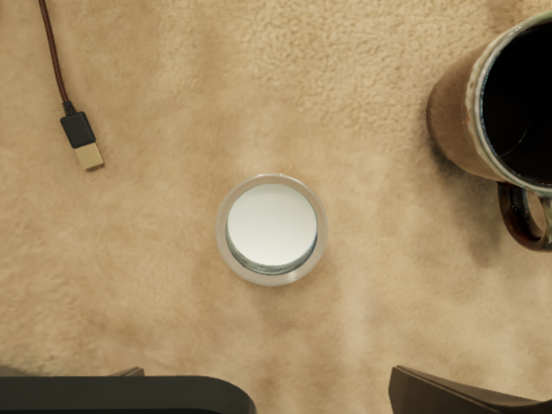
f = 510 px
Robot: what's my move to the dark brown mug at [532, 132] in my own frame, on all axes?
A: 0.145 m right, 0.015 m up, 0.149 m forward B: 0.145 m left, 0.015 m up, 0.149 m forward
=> A
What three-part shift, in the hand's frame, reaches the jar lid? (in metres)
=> 0.000 m right, 0.001 m up, 0.093 m forward.
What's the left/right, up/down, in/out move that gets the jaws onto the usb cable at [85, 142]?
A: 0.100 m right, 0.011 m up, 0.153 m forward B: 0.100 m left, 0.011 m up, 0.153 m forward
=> B
